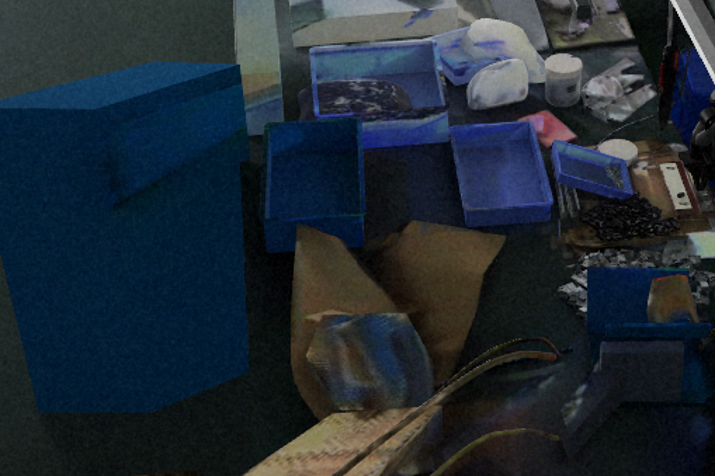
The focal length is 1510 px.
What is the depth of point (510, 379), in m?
3.44
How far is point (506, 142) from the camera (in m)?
4.22
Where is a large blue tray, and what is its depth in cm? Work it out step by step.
Position in the image: (493, 159)
Edge pixels: (458, 181), (544, 165)
Apparent span = √((544 - 458)² + (181 - 165)²) = 87 px
Real span ≈ 23.8 cm
Depth = focal length · real span / apparent span = 1510 · 23.8 / 87 = 413.1 cm
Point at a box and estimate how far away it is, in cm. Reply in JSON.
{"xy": [632, 355], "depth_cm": 328.6}
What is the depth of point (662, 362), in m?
3.30
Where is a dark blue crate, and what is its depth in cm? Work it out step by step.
Position in the image: (332, 167)
Edge pixels: (261, 187), (365, 183)
Apparent span = √((365 - 261)² + (187 - 183)²) = 104 px
Real span ≈ 26.2 cm
Depth = focal length · real span / apparent span = 1510 · 26.2 / 104 = 380.4 cm
